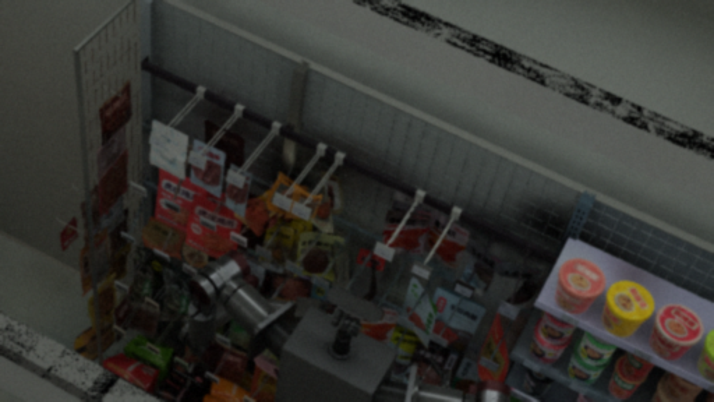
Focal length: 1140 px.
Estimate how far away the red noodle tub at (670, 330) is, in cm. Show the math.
True size ~ 15.7 cm
Opposite edges: (652, 351), (693, 311)
Size in pixels = sqrt((693 - 652)**2 + (351 - 311)**2) = 57 px
Distance from the camera = focal length * true size / size in pixels = 1140 * 15.7 / 57 = 314.0 cm
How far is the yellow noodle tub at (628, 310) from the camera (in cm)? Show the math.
True size ~ 15.6 cm
Opposite edges: (604, 327), (644, 288)
Size in pixels = sqrt((644 - 604)**2 + (327 - 288)**2) = 56 px
Distance from the camera = focal length * true size / size in pixels = 1140 * 15.6 / 56 = 317.6 cm
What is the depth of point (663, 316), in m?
3.136
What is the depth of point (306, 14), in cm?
271.8
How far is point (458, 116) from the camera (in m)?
3.554
